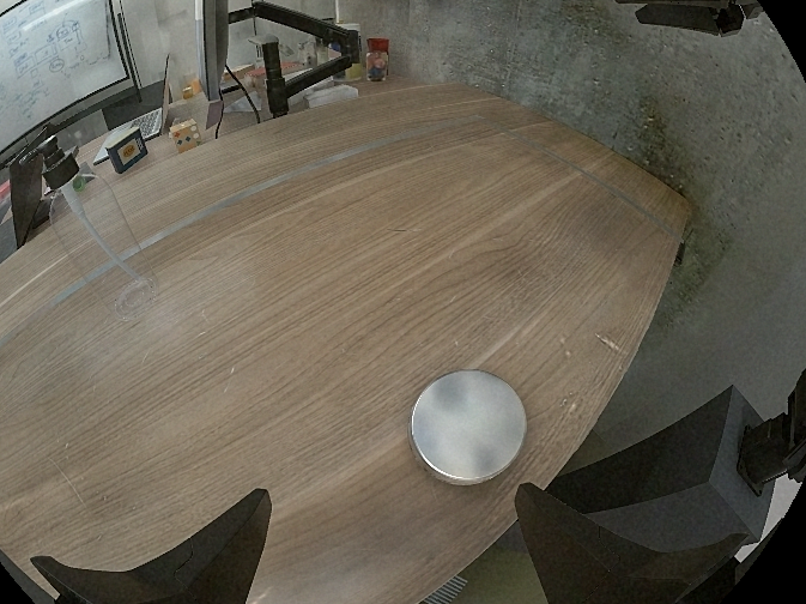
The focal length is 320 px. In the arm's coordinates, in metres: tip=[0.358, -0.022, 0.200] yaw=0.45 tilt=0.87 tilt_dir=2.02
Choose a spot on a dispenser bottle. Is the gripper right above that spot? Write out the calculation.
Dispenser bottle: pixel (102, 240)
Where the gripper would land: (386, 511)
Error right in the picture ≈ -0.237 m
Error up in the picture ≈ 0.157 m
Picture right, in the arm's axes = (cos(yaw), sin(yaw)) = (cos(0.45), sin(0.45)) = (0.900, 0.435)
Picture up, in the arm's axes = (-sin(yaw), cos(yaw)) = (-0.435, 0.900)
Move = error right · picture right + error up · picture up = -0.237 · (0.900, 0.435) + 0.157 · (-0.435, 0.900) = (-0.282, 0.038) m
Target = tip + move = (0.358, -0.022) + (-0.282, 0.038) = (0.076, 0.016) m
Distance to move = √((-0.282)² + 0.038²) = 0.285 m
Lined up (within 0.02 m)? 0.285 ≥ 0.02, so no
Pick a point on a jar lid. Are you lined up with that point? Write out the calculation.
Jar lid: pixel (484, 426)
Where the gripper would land: (386, 511)
Error right in the picture ≈ 0.067 m
Error up in the picture ≈ 0.053 m
Picture right, in the arm's axes = (cos(yaw), sin(yaw)) = (cos(0.45), sin(0.45)) = (0.900, 0.435)
Picture up, in the arm's axes = (-sin(yaw), cos(yaw)) = (-0.435, 0.900)
Move = error right · picture right + error up · picture up = 0.067 · (0.900, 0.435) + 0.053 · (-0.435, 0.900) = (0.037, 0.077) m
Target = tip + move = (0.358, -0.022) + (0.037, 0.077) = (0.395, 0.055) m
Distance to move = √(0.037² + 0.077²) = 0.085 m
Lined up (within 0.02 m)? 0.085 ≥ 0.02, so no
